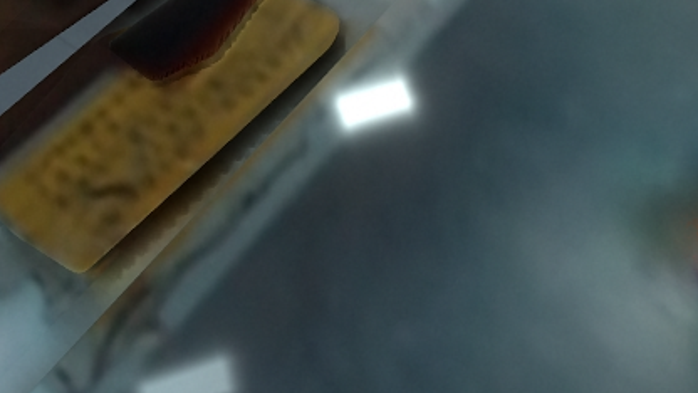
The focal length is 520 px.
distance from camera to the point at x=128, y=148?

Maybe 44.2 cm.

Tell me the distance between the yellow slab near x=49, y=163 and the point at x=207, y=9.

Roughly 18.7 cm.

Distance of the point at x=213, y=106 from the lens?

About 45.0 cm.

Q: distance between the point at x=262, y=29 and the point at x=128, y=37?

I'd say 12.0 cm.

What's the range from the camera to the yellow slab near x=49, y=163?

It's roughly 44.8 cm from the lens.

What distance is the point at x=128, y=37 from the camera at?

About 49.7 cm from the camera.

